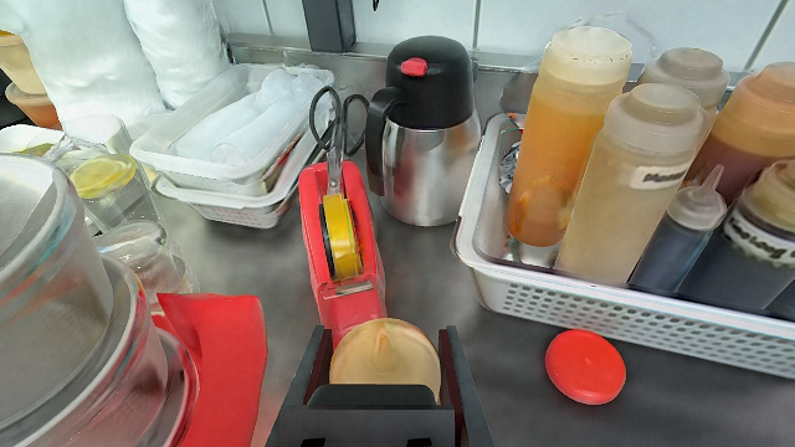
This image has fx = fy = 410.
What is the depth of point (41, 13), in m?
0.47
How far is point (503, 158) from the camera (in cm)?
52.0
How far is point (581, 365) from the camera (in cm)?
35.2
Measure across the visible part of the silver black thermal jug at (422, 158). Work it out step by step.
True span ≈ 21.0 cm
Opposite edges: (422, 36), (422, 225)
Span in the image = 225 - 36 = 189 px
